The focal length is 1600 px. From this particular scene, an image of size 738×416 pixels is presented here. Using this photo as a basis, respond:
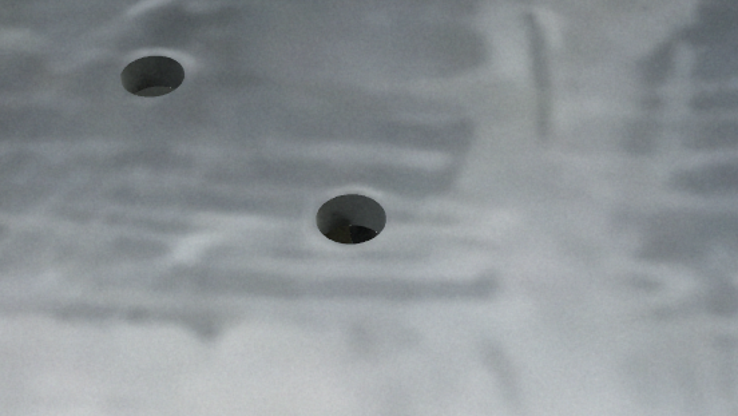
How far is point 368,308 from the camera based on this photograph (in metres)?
0.341

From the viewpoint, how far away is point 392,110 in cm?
38.6

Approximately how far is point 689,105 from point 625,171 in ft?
0.097

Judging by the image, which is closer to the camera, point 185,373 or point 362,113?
point 185,373

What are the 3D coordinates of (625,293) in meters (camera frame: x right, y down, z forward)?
(0.055, 0.018, 0.343)

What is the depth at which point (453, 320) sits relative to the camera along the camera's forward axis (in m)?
0.338

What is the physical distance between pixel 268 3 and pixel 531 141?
0.276ft

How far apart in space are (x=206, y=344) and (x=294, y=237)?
1.41 inches

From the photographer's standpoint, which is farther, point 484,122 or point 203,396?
point 484,122

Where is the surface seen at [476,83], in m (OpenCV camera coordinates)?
(0.026, -0.030, 0.393)

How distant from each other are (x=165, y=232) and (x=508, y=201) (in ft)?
0.256

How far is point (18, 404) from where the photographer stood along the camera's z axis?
1.059 ft

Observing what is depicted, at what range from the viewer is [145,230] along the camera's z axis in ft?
1.174

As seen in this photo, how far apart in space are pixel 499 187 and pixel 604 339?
0.050 metres

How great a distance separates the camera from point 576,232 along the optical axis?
356 millimetres

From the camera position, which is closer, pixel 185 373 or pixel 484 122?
pixel 185 373

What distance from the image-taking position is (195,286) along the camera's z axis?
1.134ft

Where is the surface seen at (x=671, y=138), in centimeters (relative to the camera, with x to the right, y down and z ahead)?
(7.1, -1.6, 37.8)

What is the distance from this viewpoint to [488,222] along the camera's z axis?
0.359 metres

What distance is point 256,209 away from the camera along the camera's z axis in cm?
36.2

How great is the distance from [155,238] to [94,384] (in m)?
0.043
